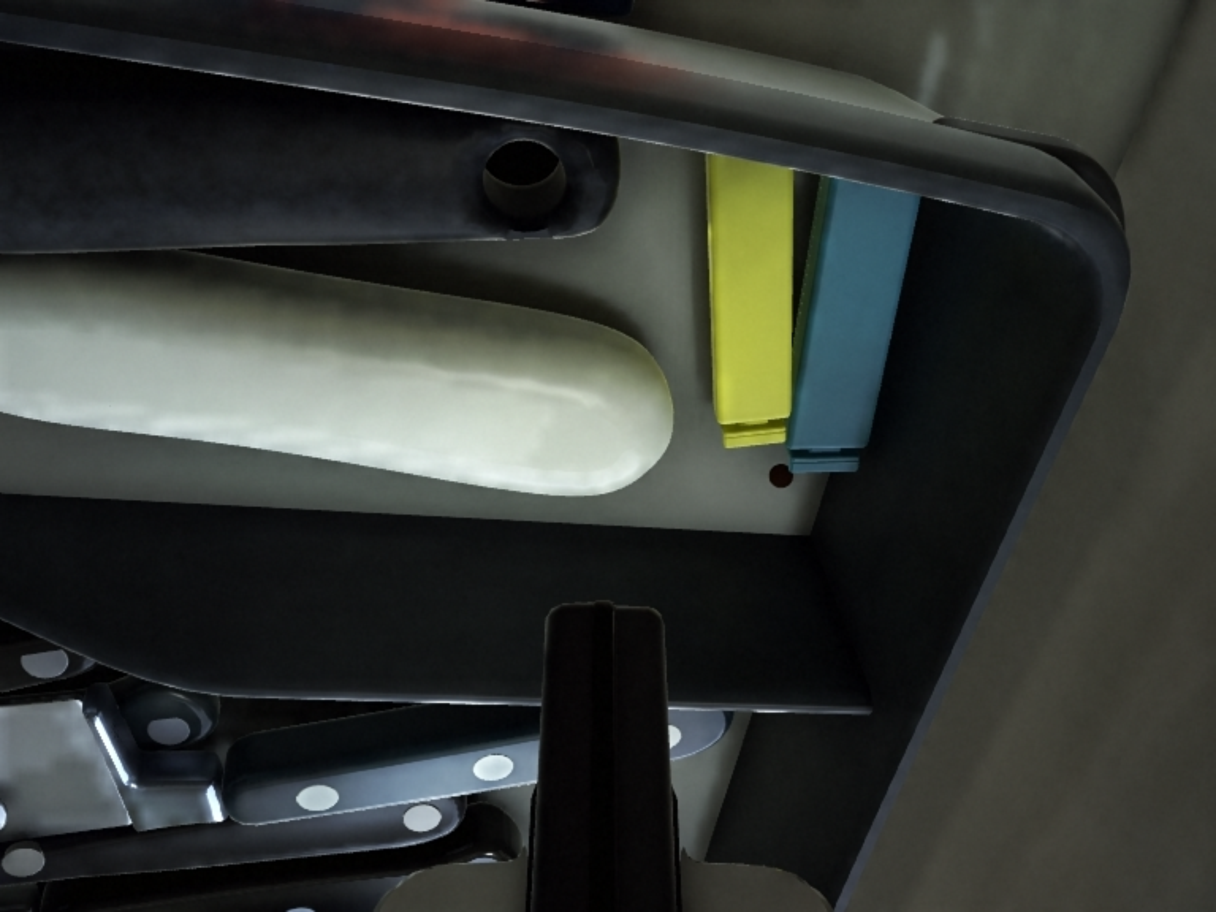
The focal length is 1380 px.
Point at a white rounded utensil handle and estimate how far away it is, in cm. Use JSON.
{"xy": [163, 368], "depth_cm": 19.8}
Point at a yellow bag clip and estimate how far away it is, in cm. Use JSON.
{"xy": [763, 239], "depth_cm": 20.7}
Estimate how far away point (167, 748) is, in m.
0.263
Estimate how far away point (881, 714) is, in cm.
23.7
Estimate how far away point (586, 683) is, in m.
0.120
